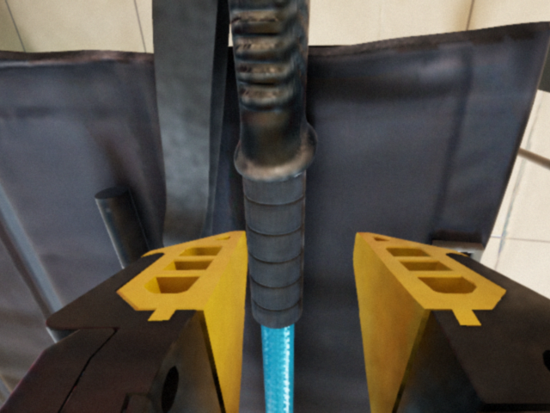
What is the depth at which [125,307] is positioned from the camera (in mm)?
57

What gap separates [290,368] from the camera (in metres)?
0.164

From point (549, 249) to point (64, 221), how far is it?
81.8cm

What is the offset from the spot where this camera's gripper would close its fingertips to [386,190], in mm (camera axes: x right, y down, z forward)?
(37, -23, 7)

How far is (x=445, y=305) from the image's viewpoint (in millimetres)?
55

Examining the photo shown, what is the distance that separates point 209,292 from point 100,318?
19 millimetres

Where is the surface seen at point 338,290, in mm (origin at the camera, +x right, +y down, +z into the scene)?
(33, 44, 158)

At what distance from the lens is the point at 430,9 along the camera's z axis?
48.5 centimetres

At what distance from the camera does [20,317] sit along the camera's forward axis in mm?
248

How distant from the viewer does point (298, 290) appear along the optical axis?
0.453 feet

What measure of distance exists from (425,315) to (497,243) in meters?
0.735

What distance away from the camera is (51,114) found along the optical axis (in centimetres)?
15.2

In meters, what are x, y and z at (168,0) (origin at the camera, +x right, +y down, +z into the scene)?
(-0.033, -0.064, 0.096)

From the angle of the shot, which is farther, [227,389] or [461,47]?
[461,47]

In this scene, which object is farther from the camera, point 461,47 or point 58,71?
point 58,71

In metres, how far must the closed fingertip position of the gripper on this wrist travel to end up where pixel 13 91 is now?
0.155

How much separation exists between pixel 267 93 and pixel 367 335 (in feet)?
0.271

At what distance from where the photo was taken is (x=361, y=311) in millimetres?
104

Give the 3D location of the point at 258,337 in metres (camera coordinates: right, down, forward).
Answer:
(-0.010, 0.081, 0.191)

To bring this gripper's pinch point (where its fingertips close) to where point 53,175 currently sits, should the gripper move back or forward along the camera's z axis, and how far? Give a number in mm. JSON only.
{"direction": "forward", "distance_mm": 50}

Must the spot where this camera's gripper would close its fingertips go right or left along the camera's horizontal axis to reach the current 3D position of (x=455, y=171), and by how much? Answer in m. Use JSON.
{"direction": "right", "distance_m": 0.061}

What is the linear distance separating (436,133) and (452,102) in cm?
1.2

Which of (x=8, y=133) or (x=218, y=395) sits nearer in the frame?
(x=218, y=395)

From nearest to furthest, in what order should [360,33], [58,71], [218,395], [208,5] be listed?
[218,395] → [208,5] → [58,71] → [360,33]

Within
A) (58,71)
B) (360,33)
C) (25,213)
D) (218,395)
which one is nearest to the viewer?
(218,395)

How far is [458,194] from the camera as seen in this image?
12.0cm

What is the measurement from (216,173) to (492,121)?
0.110m
